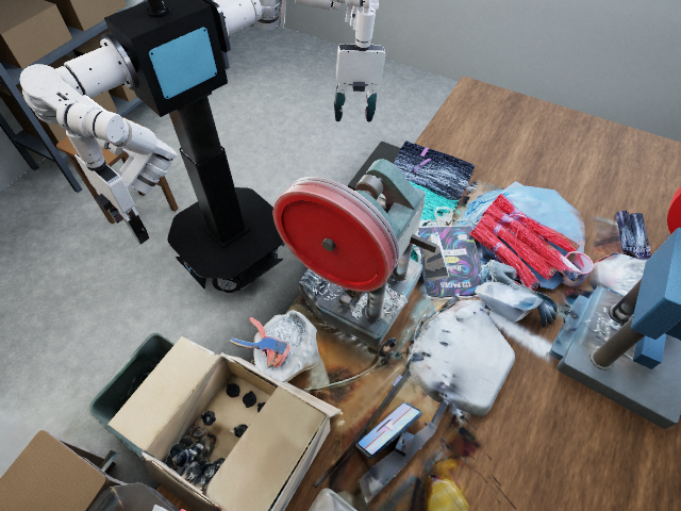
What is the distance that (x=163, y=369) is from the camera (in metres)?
1.192

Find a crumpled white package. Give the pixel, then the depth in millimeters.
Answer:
[513,300], 1346 millimeters

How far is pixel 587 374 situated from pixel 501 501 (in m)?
0.410

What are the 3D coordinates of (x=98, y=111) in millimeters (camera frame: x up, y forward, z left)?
(323, 1053, 542)

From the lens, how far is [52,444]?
4.899 ft

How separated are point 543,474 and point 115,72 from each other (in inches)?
64.67

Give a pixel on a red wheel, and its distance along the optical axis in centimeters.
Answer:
(339,220), 93.1 centimeters

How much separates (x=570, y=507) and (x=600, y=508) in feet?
0.231

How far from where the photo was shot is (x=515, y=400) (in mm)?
1273

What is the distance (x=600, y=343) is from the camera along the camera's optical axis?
131.3 centimetres

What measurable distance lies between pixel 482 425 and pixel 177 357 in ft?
2.675

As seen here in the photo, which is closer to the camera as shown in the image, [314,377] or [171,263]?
[314,377]

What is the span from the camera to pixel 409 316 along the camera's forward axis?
4.666 ft

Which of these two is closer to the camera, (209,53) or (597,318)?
(597,318)

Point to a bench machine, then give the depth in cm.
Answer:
(394, 195), 112.9 cm

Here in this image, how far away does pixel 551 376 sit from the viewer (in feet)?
4.306

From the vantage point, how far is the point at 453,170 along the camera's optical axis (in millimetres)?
1735

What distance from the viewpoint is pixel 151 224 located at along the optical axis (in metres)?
2.723

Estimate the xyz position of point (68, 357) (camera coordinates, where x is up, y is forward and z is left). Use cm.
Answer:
(-48.6, 224.6, 129.9)

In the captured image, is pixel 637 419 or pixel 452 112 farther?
pixel 452 112

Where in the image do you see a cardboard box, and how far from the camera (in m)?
[204, 375], 1.166 m
